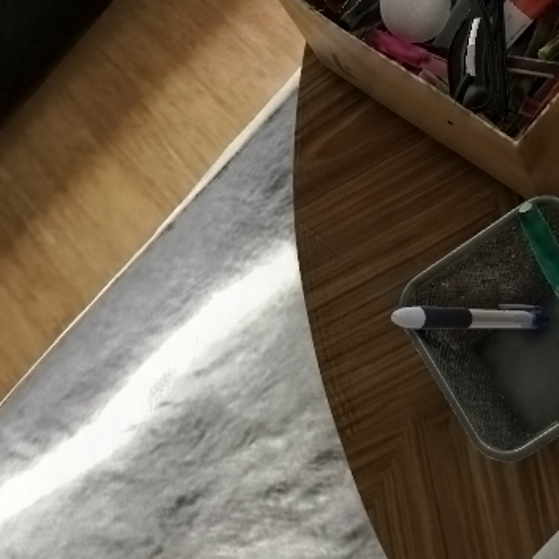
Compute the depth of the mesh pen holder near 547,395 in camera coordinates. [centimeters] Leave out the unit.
41.3
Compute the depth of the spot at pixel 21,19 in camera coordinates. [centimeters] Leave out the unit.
184.3
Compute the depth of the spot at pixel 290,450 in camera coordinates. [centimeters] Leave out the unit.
96.9
